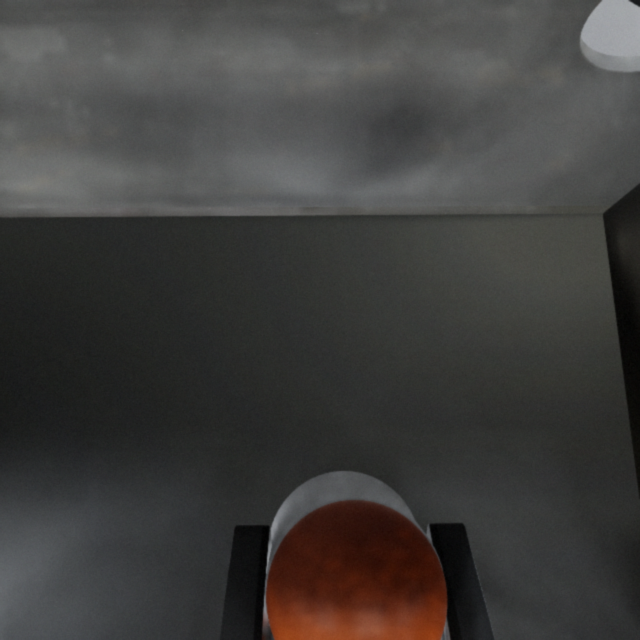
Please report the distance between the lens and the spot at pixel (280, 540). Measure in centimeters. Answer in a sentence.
From where the picture was taken, the spot at pixel (280, 540) is about 10.2 cm away.
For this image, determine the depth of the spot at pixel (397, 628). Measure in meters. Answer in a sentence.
From where the picture was taken, the spot at pixel (397, 628) is about 0.087 m away.
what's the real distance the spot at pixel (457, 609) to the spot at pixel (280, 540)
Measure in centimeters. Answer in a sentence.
The distance of the spot at pixel (457, 609) from the spot at pixel (280, 540) is about 3.2 cm.
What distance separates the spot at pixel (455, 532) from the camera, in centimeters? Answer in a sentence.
The distance between the lens and the spot at pixel (455, 532) is 11.2 cm.
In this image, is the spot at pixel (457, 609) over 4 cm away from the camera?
yes
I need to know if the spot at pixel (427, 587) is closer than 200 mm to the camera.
yes
